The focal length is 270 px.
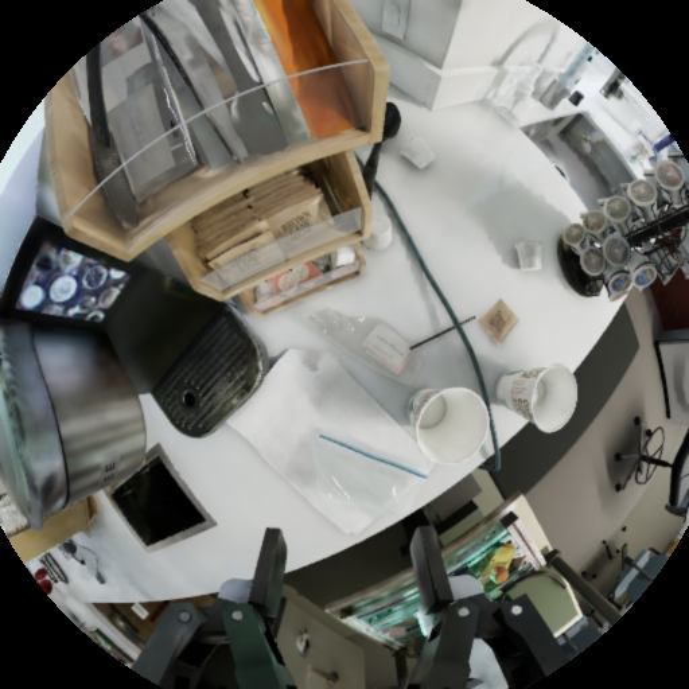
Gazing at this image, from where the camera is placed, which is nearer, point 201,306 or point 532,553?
point 201,306

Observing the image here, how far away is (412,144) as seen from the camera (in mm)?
351

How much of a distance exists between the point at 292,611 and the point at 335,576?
0.407m

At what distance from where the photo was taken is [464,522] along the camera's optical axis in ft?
3.215

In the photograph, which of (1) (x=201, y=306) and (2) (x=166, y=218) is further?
(1) (x=201, y=306)

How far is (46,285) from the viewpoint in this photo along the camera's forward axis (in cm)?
9.8

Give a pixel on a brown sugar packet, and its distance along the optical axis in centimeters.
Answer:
(495,327), 37.3 centimeters

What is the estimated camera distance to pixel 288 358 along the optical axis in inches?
14.88

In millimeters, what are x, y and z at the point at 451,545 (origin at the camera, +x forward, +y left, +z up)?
(484, -259, -487)

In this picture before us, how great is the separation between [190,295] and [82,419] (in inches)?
7.29

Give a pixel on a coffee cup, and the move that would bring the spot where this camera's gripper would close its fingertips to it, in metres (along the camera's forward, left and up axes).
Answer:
(517,389), offset (0.205, -0.230, 0.023)

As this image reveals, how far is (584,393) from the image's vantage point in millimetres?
1189

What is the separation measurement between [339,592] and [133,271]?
6.366 ft

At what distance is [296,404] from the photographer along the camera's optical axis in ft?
1.240

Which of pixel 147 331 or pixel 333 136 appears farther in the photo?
pixel 147 331

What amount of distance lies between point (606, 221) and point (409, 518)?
989 mm

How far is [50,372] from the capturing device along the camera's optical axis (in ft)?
0.337

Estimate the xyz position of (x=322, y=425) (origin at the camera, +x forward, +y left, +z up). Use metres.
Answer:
(0.376, 0.032, -0.118)

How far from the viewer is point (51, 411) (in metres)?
0.092
